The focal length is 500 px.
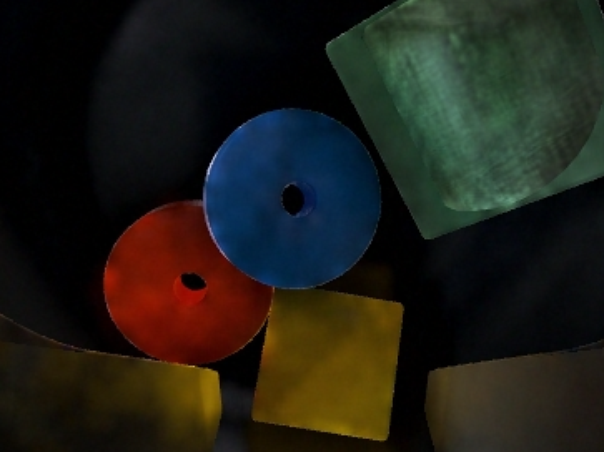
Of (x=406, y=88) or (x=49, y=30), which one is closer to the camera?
(x=406, y=88)

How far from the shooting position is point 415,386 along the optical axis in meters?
0.118

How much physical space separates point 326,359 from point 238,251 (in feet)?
0.099

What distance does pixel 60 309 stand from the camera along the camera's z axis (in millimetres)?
114

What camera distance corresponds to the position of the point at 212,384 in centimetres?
10.4

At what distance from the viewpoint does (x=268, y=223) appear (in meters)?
0.098

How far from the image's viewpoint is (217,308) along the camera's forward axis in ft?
0.361

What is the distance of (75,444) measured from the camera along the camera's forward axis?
0.167 ft

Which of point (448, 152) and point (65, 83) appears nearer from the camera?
point (448, 152)

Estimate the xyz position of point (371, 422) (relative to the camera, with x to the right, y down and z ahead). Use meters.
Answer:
(0.014, 0.041, 0.102)

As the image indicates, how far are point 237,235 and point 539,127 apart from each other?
0.056 meters

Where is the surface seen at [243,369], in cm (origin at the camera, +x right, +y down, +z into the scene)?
(-1.4, 3.6, 12.4)

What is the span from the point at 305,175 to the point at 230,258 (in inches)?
0.87

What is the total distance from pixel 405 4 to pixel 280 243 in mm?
48

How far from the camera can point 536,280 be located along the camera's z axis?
0.110m

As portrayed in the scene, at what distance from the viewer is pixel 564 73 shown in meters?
0.070

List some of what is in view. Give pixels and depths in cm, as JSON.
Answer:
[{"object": "blue round toy block", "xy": [336, 173], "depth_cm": 10.1}, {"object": "yellow cube block", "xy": [310, 356], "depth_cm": 10.5}, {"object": "green toy block", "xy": [461, 117], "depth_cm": 7.7}]

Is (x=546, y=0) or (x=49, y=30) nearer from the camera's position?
(x=546, y=0)
